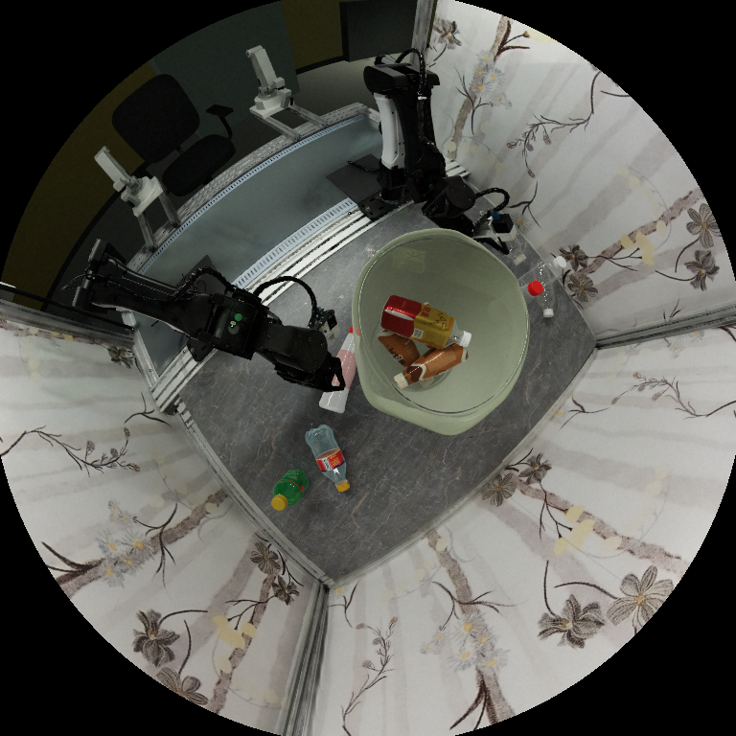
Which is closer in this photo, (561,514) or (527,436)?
(561,514)

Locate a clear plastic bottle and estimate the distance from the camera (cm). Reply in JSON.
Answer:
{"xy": [328, 454], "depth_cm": 53.9}

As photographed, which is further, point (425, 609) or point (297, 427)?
point (297, 427)

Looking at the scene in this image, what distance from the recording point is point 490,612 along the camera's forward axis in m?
0.271

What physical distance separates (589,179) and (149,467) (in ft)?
4.182

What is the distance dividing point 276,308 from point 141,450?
1.685 feet

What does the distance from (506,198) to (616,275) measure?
1.496 ft

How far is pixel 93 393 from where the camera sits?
0.380 meters

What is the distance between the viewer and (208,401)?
607 mm

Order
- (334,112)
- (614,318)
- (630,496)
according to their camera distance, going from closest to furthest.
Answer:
(630,496), (614,318), (334,112)

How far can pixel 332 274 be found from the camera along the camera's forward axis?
63.0 centimetres

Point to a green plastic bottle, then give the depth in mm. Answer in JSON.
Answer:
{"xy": [296, 489], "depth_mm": 493}

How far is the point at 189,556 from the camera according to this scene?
357 millimetres

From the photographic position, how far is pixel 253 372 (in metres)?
0.612

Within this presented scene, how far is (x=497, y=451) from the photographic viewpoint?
598 millimetres

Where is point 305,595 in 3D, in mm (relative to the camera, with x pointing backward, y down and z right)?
(-530, 653, -180)

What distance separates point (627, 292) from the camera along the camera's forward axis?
17.61 inches

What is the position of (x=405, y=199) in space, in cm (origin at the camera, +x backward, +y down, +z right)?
(-62.7, -47.7, 10.7)

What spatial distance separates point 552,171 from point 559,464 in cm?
74.6

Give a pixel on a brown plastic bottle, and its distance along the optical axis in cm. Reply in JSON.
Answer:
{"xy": [448, 359], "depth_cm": 51.0}
